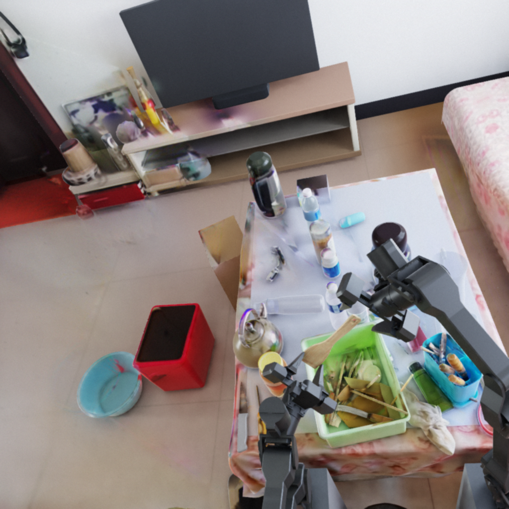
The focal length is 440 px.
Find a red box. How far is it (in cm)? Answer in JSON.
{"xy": [182, 343], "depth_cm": 182.0}
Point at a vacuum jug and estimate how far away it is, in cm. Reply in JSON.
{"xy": [266, 196], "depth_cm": 180.9}
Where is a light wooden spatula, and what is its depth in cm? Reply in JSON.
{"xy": [318, 353], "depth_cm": 107.2}
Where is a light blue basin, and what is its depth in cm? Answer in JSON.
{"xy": [95, 398], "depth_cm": 206.8}
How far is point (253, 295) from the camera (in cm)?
164.8
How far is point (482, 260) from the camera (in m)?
2.012
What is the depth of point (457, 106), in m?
2.174
